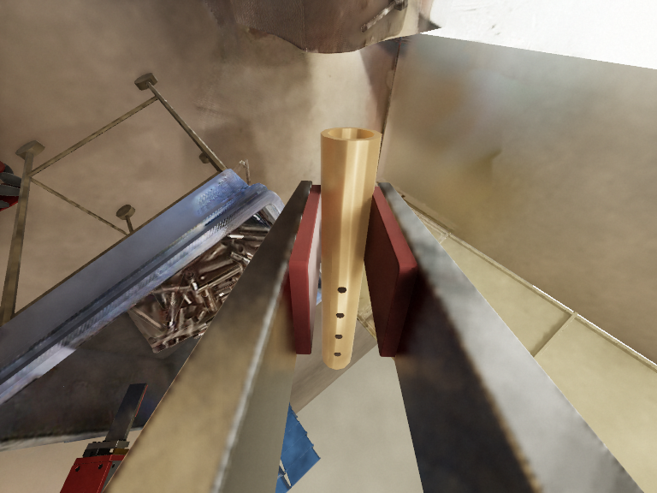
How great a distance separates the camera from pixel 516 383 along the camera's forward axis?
21 mm

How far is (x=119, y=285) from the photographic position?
30.3cm

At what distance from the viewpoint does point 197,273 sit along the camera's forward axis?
407 mm

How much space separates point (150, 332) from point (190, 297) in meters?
0.109

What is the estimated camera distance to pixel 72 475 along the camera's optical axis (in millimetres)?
282

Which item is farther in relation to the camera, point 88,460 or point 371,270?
point 88,460

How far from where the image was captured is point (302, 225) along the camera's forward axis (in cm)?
4.8

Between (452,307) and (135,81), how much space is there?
1.085 m

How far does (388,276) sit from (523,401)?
0.99 inches

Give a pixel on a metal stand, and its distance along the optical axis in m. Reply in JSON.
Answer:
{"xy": [17, 234], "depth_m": 0.461}

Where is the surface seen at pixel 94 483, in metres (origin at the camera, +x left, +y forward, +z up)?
(0.272, 0.278, -0.275)

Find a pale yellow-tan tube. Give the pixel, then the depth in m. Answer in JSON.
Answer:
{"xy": [344, 246], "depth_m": 0.071}

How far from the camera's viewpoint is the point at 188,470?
0.016 m

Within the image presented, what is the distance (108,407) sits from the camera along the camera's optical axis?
419 mm

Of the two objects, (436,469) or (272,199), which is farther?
(272,199)

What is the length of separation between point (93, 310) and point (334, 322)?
0.366 metres

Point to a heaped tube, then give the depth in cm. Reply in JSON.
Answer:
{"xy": [182, 288], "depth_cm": 40.0}

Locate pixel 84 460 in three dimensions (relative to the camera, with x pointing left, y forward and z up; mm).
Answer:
(297, 291, -261)

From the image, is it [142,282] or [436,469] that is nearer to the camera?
[436,469]

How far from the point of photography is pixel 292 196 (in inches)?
2.37
